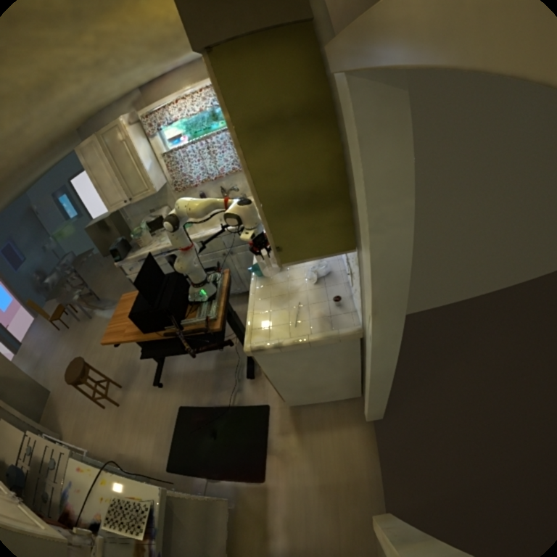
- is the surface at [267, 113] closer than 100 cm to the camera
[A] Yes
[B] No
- [A] Yes
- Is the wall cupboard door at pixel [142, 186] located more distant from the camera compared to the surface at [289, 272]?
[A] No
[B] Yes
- [B] Yes
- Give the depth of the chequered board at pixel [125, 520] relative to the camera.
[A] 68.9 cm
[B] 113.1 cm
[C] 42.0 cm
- [A] 68.9 cm
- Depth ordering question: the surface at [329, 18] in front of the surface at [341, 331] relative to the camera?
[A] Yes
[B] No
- [A] Yes
